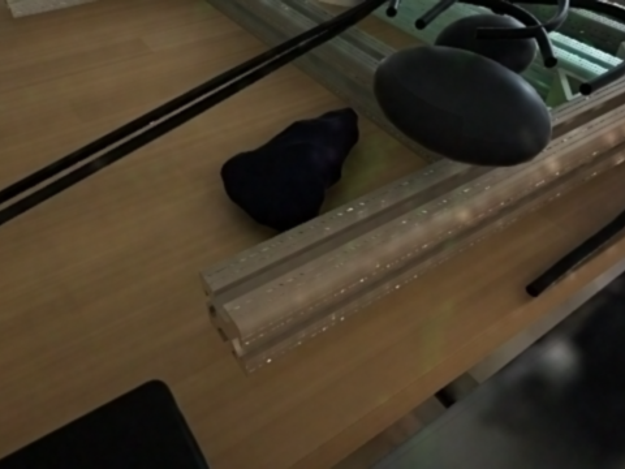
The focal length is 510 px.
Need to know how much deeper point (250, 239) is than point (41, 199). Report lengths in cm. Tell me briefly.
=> by 6.0 centimeters
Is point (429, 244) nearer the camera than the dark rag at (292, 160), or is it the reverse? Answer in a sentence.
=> It looks like point (429, 244) is nearer.
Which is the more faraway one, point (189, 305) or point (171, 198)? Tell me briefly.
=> point (171, 198)
